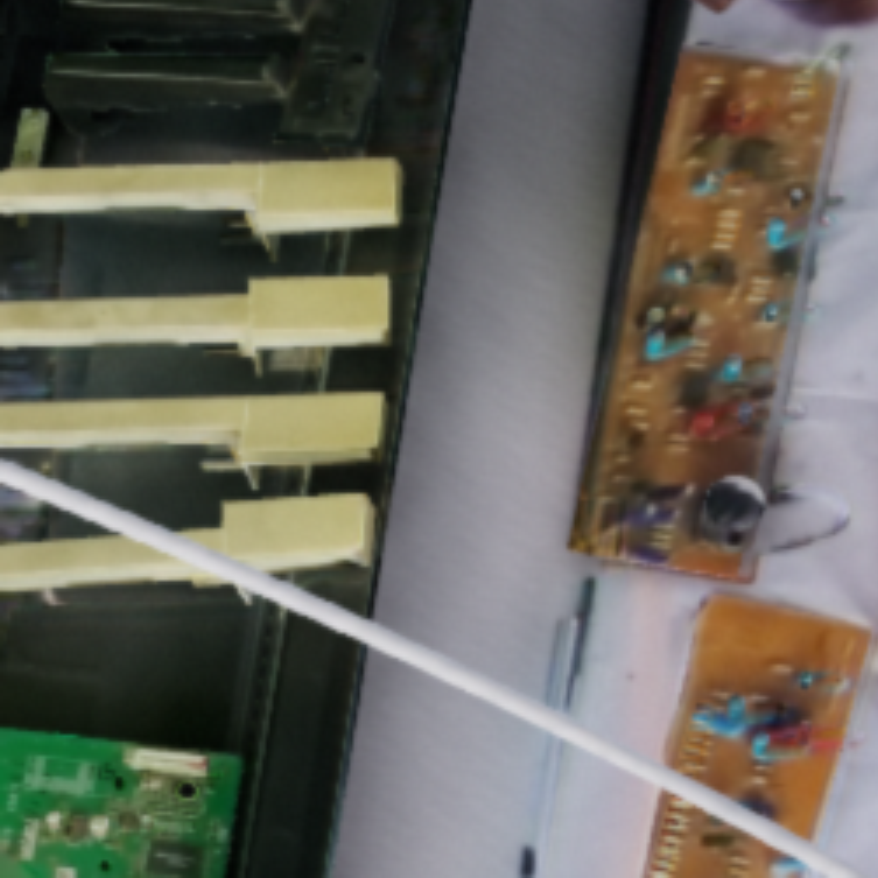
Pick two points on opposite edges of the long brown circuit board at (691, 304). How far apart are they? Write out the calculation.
Actual size ≈ 5.7 cm
Opposite edges: (626, 290), (786, 325)
Size in the image = √((786 - 626)² + (325 - 290)²) = 164 px
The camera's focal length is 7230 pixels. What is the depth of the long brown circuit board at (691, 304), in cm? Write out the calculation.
Depth = focal length · actual size / size in the image = 7230 · 5.7 / 164 = 251.3 cm
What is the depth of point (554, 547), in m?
2.468
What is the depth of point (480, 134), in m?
2.545
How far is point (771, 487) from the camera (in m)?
2.481
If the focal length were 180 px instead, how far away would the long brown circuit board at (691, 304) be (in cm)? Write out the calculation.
Depth = focal length · actual size / size in the image = 180 · 5.7 / 164 = 6.3 cm
